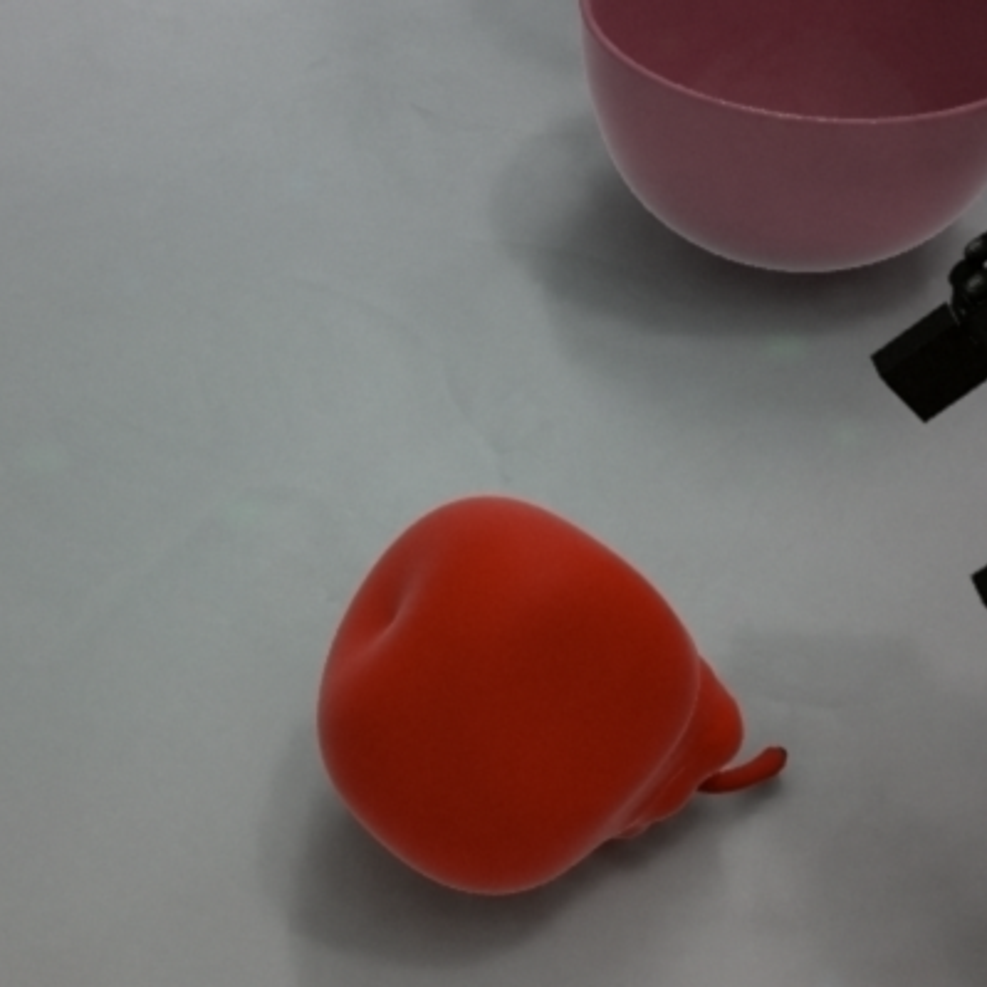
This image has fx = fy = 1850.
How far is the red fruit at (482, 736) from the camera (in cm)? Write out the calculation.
True size ≈ 7.6 cm
Edges: (368, 828), (662, 595)
Size in pixels = √((662 - 368)² + (828 - 595)²) = 375 px
Distance from the camera = focal length · true size / size in pixels = 1850 · 7.6 / 375 = 37.5 cm
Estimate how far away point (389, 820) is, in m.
0.371
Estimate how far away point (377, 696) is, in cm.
36.5
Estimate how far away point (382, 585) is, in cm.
39.2
